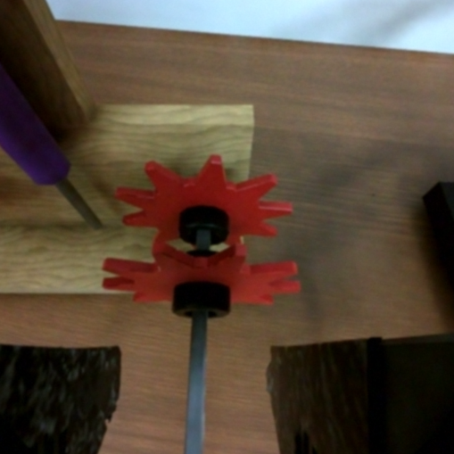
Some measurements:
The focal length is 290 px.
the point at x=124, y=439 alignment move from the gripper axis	5 centimetres to the left, then 7 centimetres down
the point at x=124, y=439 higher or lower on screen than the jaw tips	lower
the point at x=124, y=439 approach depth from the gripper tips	7 centimetres
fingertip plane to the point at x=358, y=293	11 centimetres
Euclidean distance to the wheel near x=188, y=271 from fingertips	3 centimetres
